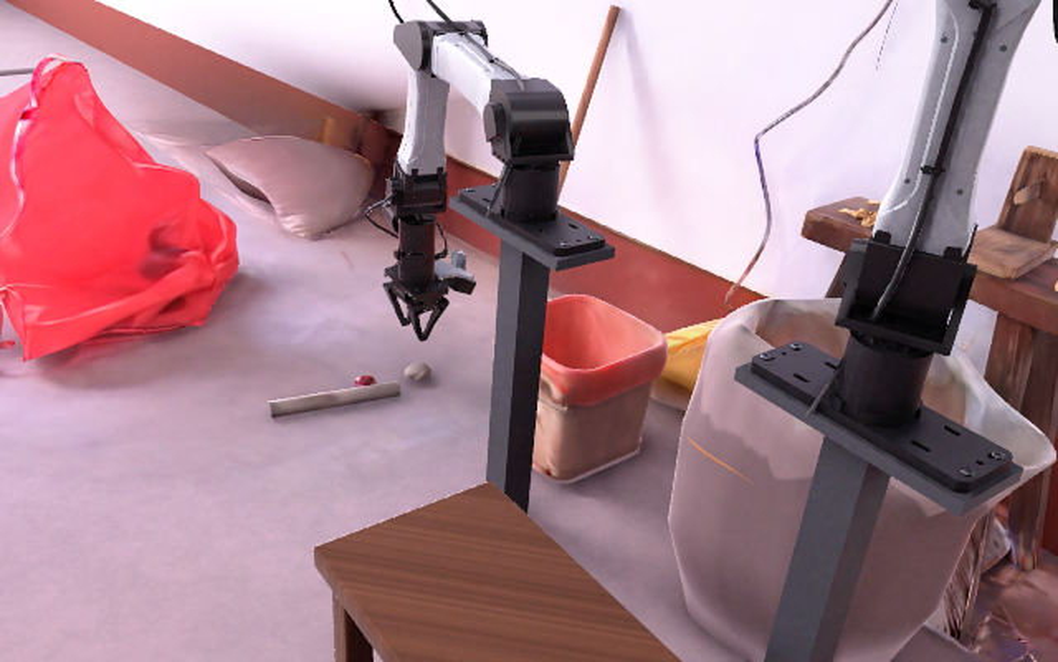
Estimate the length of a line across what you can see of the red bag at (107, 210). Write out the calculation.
Real size: about 44.5 cm
Edges: (77, 62), (132, 334)
Apparent size = sqrt((132 - 77)^2 + (334 - 62)^2) = 278 px
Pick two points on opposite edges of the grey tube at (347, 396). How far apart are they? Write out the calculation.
Real size: about 20.3 cm
Edges: (269, 410), (399, 388)
Apparent size = sqrt((399 - 269)^2 + (410 - 388)^2) = 132 px
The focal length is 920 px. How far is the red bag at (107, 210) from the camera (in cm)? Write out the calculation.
Distance = focal length * real size / apparent size = 920 * 44.5 / 278 = 147.3 cm
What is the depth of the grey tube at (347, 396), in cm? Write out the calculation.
Distance = focal length * real size / apparent size = 920 * 20.3 / 132 = 141.5 cm
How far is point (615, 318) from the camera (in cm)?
138.3
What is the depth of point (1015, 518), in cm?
120.3
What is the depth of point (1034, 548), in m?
1.202
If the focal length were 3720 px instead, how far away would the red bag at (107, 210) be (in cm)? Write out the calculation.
Distance = focal length * real size / apparent size = 3720 * 44.5 / 278 = 595.5 cm
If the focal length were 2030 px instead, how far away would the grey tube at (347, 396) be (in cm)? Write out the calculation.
Distance = focal length * real size / apparent size = 2030 * 20.3 / 132 = 312.2 cm
